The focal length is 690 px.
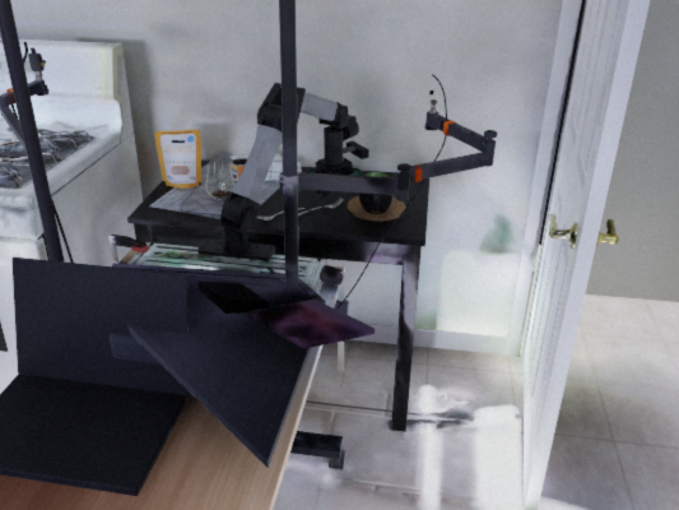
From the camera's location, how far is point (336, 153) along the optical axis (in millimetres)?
2046

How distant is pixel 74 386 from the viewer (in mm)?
1379

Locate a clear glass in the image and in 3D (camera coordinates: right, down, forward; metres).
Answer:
(219, 181), at (-0.371, -0.227, 2.116)

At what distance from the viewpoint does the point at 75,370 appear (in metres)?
1.388

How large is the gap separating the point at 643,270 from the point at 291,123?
2.251m

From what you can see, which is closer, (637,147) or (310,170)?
(310,170)

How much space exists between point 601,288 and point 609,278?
2.33 inches

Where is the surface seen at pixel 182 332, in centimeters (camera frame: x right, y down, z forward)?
(-30.7, 15.1, 133.4)

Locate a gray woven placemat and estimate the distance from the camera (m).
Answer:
[175,199], 2.187 m

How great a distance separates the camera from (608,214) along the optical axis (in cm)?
293.3

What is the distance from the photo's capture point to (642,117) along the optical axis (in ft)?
8.932

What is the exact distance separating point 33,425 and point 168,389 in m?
0.256

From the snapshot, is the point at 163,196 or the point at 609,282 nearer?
the point at 163,196

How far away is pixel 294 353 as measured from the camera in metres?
1.280

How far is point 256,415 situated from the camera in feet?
3.719

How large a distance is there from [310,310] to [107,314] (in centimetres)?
40.3

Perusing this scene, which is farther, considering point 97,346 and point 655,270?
point 655,270

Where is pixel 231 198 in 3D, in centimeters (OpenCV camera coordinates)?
(-28.3, -14.8, 178.3)

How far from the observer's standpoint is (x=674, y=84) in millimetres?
2648
